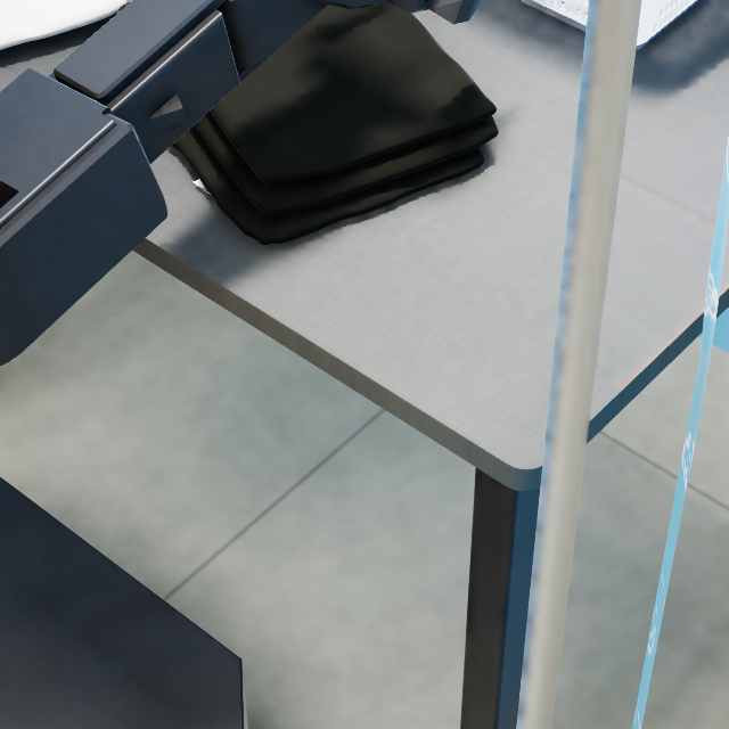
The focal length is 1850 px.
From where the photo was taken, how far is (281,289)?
125.5 centimetres

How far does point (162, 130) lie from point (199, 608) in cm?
93.8

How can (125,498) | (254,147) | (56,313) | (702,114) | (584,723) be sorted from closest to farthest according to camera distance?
(56,313), (254,147), (702,114), (584,723), (125,498)

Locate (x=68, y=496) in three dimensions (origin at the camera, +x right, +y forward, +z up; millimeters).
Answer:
(-335, 2090, -149)

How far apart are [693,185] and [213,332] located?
1035 mm

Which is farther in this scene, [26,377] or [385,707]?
[26,377]

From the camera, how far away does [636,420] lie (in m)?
2.165

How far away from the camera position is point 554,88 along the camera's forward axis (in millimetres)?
1406

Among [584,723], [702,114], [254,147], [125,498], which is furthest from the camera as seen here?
[125,498]

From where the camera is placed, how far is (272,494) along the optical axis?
209.0 centimetres

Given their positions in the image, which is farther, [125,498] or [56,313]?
[125,498]

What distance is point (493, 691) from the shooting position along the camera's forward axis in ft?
4.576

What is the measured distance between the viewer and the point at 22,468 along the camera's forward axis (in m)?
2.118

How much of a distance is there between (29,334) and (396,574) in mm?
997

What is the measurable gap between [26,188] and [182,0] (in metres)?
0.169

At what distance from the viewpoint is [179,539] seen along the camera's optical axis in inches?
80.56

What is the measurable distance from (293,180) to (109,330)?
3.355 ft

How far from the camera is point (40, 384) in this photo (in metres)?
2.210

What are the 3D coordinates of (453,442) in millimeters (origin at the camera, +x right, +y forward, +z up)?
(57, 1174, -50)

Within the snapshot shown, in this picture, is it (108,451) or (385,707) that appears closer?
(385,707)

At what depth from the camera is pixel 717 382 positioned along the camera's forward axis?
2207mm

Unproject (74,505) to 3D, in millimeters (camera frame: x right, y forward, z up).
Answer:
(-327, 2081, -158)

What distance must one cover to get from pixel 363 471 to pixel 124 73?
3.504 feet
